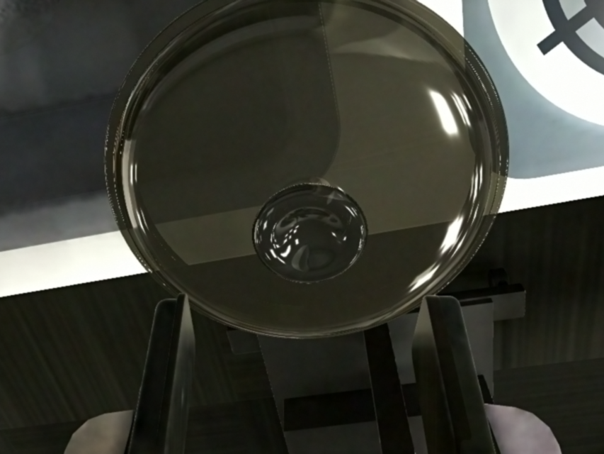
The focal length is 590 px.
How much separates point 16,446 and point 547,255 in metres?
1.406

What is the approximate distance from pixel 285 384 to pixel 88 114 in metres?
1.100

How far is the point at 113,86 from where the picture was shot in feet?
0.782

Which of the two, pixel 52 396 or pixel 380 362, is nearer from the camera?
pixel 380 362

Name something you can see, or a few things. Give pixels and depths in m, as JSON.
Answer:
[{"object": "dark lid", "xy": [226, 167], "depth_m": 0.156}]

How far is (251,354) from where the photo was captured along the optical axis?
138.2cm

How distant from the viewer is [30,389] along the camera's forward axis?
56.45 inches

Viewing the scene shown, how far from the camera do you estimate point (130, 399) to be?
1.456m

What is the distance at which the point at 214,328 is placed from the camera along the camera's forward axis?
4.396 ft

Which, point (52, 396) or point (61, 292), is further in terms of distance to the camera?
point (52, 396)

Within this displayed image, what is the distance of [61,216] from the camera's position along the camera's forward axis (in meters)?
0.191

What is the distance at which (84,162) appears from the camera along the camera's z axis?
0.202 metres

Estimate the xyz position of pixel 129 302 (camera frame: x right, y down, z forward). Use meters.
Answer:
(-0.382, 0.167, 1.298)

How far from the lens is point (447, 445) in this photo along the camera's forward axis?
0.357 ft

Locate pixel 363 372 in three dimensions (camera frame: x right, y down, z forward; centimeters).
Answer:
(13.0, 30.6, 124.4)

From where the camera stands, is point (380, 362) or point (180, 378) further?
point (380, 362)

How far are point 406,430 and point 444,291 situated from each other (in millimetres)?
434

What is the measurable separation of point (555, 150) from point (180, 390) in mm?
134
